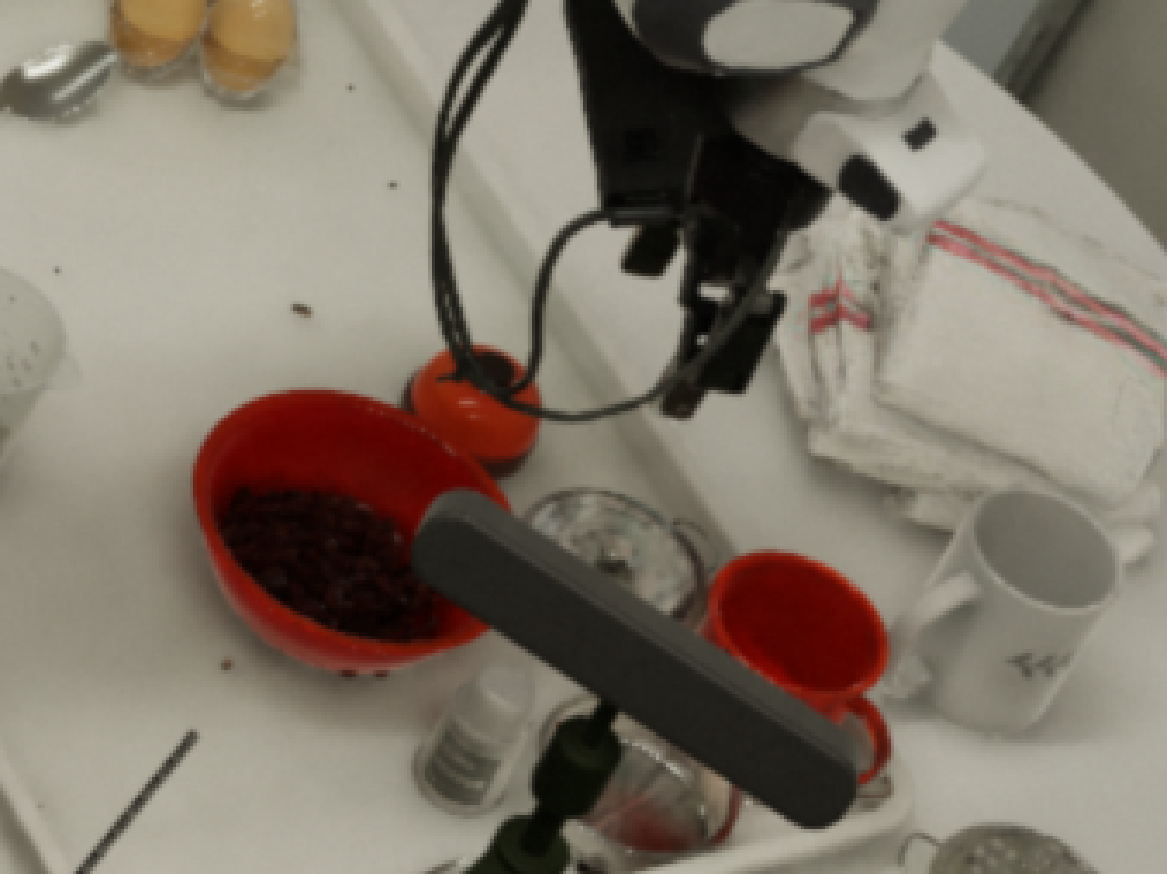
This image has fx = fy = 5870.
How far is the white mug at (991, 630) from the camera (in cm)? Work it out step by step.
Actual span ≈ 12.3 cm
Opposite edges: (936, 714), (1076, 505)
Span in pixels = √((1076 - 936)² + (714 - 505)²) = 252 px
Depth = focal length × actual span / span in pixels = 5870 × 12.3 / 252 = 286.5 cm
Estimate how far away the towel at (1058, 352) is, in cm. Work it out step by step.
Actual span ≈ 15.9 cm
Opposite edges: (880, 272), (1163, 400)
Span in pixels = √((1163 - 880)² + (400 - 272)²) = 311 px
Depth = focal length × actual span / span in pixels = 5870 × 15.9 / 311 = 300.1 cm
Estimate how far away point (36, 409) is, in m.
2.799
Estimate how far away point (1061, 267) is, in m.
3.016
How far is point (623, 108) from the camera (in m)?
2.589
